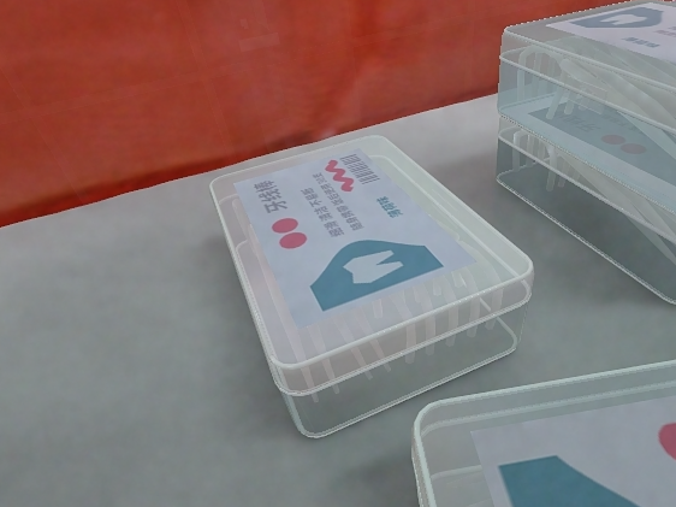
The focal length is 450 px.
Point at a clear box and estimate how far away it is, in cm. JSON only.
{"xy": [425, 287], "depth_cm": 8.9}
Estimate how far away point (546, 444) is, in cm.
6.4
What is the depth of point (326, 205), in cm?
11.5
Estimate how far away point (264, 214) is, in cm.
11.4
